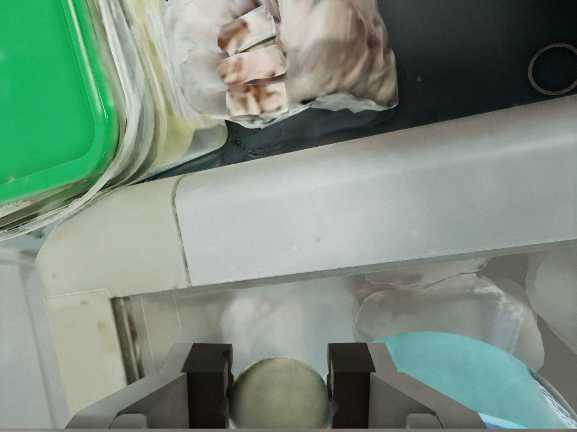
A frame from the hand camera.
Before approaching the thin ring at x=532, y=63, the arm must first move 192 mm to the right and 105 mm up.
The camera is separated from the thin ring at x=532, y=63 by 373 mm.
